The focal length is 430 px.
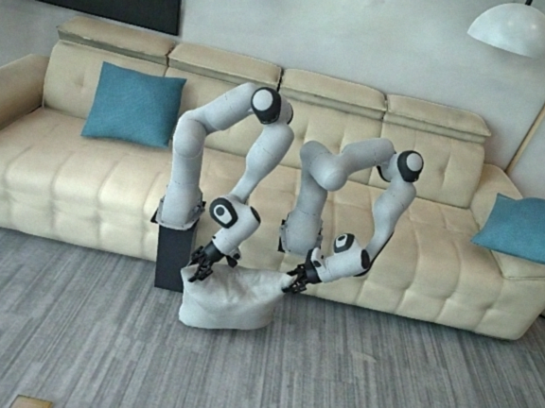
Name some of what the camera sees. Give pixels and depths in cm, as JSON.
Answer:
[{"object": "blue cushion", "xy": [151, 117], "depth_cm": 206.5}, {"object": "floor lamp", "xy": [519, 26], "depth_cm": 180.4}, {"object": "light grey cushion", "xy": [230, 290], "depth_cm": 160.5}]

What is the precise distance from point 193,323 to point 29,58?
1780mm

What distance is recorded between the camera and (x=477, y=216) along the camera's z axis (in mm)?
2265

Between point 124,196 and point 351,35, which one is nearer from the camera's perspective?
point 124,196

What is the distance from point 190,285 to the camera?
61.28 inches

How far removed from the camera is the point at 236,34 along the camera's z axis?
2394mm

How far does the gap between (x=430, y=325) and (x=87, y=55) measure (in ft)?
7.34

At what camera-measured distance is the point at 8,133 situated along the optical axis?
1989 mm

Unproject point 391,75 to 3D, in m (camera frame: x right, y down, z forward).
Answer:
(0.674, -0.732, 2.425)

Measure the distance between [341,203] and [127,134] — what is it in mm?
1083

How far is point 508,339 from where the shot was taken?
2.08 meters

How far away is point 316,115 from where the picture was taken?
2318 millimetres

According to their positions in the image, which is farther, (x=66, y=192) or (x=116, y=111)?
(x=116, y=111)

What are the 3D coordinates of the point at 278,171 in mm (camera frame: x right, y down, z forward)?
(33, -171, 2254)

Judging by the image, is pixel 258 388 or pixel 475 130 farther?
pixel 475 130

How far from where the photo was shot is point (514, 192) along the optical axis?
230.9 cm

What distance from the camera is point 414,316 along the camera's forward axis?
2026 mm

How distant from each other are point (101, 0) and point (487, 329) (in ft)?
8.54
